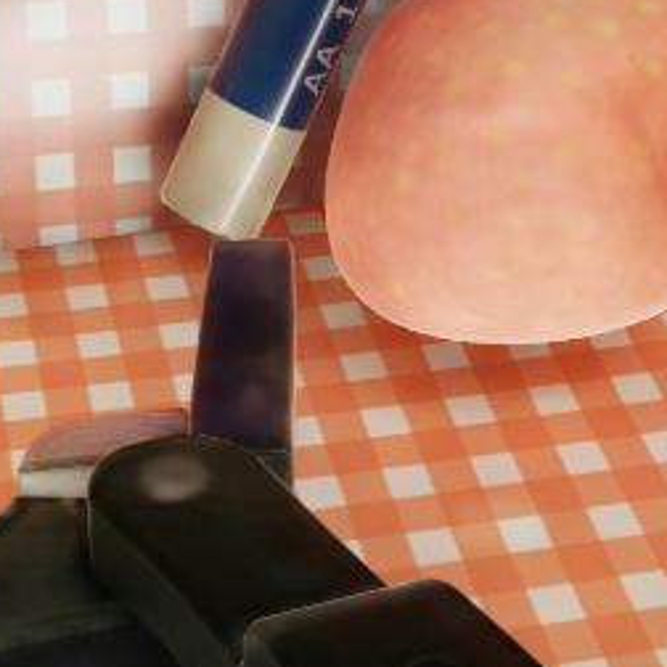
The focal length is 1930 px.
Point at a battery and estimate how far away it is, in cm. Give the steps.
Pixel: (326, 1)
Opposite edges: (235, 23), (335, 69)
Apparent size = √((335 − 235)² + (69 − 23)²) = 110 px
Real size ≈ 1.4 cm
Distance = focal length × real size / apparent size = 1930 × 1.4 / 110 = 24.6 cm
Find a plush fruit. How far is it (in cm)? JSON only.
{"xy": [567, 162], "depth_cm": 19.8}
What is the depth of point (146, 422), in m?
0.14
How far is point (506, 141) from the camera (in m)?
0.20
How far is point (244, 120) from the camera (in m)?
0.24
